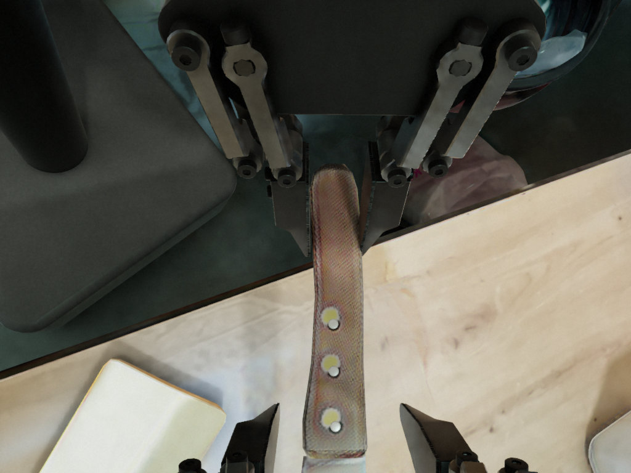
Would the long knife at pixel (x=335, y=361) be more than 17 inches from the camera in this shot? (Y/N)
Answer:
N
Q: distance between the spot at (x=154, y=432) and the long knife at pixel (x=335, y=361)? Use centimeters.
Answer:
It's about 19.2 centimeters.
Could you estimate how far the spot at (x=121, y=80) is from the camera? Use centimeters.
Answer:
The camera is 100.0 centimeters from the spot at (x=121, y=80).
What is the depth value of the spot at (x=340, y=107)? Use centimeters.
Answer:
Around 12.5 centimeters.
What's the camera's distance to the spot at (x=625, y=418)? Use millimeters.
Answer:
480 millimeters or so.
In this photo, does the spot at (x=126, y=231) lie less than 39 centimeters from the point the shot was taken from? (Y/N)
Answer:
N
